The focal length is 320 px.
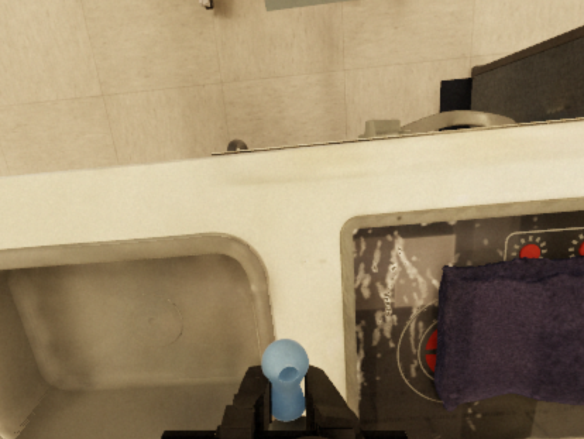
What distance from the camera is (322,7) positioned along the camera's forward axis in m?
0.800

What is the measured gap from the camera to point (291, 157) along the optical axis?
0.200 meters

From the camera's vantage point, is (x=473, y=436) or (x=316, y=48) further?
(x=316, y=48)

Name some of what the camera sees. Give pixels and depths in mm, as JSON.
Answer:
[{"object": "purple cloth", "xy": [501, 347], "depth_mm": 207}]

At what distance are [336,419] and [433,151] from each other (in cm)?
15.7

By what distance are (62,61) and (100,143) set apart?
203 mm

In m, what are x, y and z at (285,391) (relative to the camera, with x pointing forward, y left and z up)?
(0.150, 0.003, -0.084)

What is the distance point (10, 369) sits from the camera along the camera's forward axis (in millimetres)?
261

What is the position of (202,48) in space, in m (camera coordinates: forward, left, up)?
(0.817, 0.219, 0.409)

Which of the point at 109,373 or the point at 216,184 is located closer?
the point at 216,184

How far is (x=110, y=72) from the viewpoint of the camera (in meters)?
0.827

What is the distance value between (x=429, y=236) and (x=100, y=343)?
30.5cm

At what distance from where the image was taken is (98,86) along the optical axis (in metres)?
0.834

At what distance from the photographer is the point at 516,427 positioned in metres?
0.236

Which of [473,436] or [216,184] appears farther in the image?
[473,436]

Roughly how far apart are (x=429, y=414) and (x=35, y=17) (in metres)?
1.109

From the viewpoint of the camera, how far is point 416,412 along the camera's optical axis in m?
0.234

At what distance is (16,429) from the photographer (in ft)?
0.816
